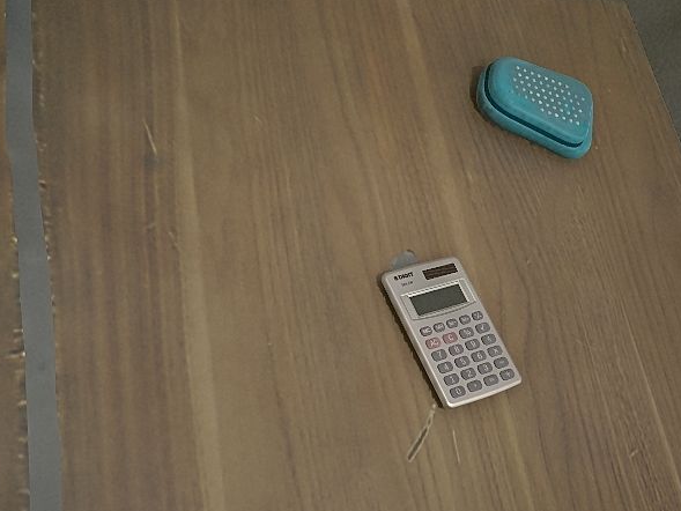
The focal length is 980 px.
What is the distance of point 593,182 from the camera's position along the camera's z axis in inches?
27.03

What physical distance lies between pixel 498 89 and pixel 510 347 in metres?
0.184

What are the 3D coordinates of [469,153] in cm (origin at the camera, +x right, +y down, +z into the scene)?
(8.6, -6.8, 65.3)

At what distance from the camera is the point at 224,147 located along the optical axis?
1.890ft

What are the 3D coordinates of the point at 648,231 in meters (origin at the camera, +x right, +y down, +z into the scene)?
(0.214, -0.016, 0.682)

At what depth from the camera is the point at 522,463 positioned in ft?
1.789

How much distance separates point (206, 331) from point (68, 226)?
0.297ft

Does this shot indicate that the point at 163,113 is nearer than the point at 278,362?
No

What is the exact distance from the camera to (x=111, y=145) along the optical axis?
0.546 meters

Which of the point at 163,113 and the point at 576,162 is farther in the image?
the point at 576,162

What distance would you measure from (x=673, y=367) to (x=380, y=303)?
8.05 inches

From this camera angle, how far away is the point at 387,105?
2.119 ft

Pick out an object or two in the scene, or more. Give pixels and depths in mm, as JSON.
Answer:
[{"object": "calculator", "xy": [442, 284], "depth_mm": 577}, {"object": "teal case", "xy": [549, 109], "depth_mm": 670}]

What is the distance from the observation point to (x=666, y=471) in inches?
22.92

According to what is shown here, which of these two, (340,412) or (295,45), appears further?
(295,45)

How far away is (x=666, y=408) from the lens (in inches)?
23.89

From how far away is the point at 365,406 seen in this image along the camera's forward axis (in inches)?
20.67

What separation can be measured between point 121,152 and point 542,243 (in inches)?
10.79
